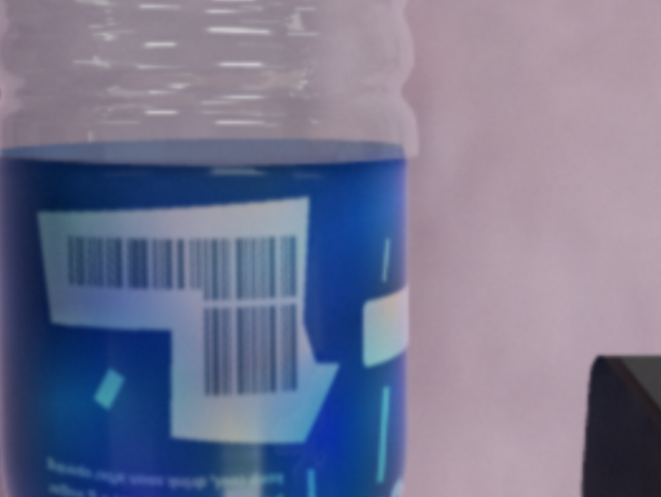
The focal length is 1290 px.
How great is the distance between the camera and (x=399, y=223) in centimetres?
18.7

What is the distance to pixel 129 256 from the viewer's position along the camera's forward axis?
166 millimetres

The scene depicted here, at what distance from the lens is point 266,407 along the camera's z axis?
17.0cm

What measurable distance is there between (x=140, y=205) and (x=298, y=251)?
22 mm

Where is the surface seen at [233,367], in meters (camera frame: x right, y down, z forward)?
(-0.013, 0.015, 0.168)

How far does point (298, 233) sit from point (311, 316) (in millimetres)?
11

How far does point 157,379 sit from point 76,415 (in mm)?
13

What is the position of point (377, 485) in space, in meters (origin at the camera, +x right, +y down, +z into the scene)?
(0.006, 0.033, 0.184)

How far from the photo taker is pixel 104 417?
0.558 feet

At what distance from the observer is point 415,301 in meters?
0.234

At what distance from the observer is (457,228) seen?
0.233 m

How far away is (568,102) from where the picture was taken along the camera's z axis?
0.232 meters

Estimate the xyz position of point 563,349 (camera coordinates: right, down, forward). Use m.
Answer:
(0.041, 0.018, 0.237)

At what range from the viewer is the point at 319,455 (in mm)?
175

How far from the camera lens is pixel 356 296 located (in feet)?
0.581
